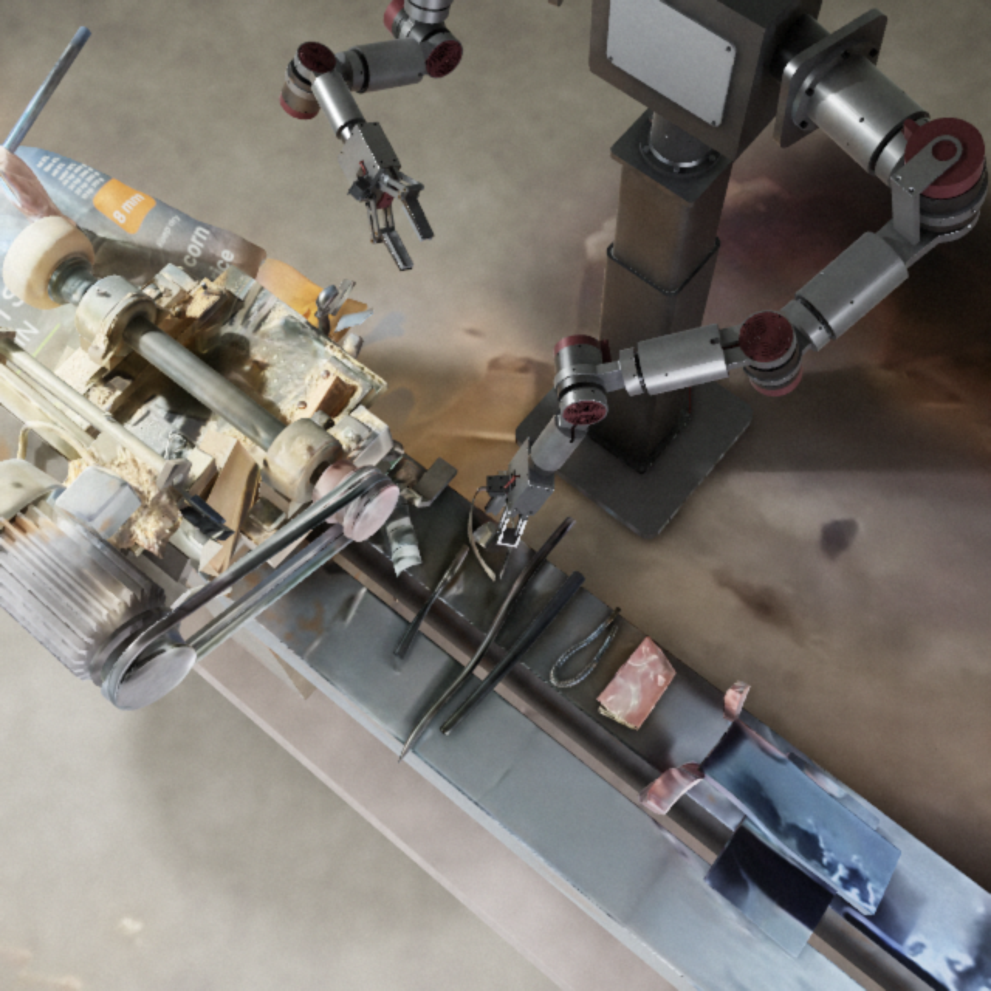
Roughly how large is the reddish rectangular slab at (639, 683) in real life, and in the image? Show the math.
Physical size ~ 12.4 cm
Opposite edges: (613, 719), (662, 653)
Apparent size = sqrt((662 - 613)**2 + (719 - 653)**2) = 82 px
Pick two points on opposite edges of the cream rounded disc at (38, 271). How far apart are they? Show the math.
Physical size ~ 12.7 cm
Opposite edges: (18, 297), (74, 226)
Apparent size = sqrt((74 - 18)**2 + (297 - 226)**2) = 90 px
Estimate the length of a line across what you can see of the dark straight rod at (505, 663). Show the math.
Physical size ~ 32.2 cm
Opposite edges: (444, 734), (582, 574)
Apparent size = sqrt((582 - 444)**2 + (734 - 574)**2) = 211 px
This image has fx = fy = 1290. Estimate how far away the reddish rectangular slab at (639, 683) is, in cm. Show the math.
Depth = focal length * physical size / apparent size = 1290 * 12.4 / 82 = 195.1 cm
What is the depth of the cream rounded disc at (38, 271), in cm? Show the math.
Depth = focal length * physical size / apparent size = 1290 * 12.7 / 90 = 182.0 cm
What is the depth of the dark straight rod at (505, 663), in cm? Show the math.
Depth = focal length * physical size / apparent size = 1290 * 32.2 / 211 = 196.9 cm
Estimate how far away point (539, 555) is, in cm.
201.4
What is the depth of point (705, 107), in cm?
184.7
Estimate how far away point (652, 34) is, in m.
1.80
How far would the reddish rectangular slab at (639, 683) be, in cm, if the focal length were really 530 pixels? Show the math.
Depth = focal length * physical size / apparent size = 530 * 12.4 / 82 = 80.1 cm
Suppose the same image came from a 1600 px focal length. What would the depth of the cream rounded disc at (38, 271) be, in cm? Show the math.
Depth = focal length * physical size / apparent size = 1600 * 12.7 / 90 = 225.8 cm
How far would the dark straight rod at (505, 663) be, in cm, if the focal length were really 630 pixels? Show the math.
Depth = focal length * physical size / apparent size = 630 * 32.2 / 211 = 96.1 cm
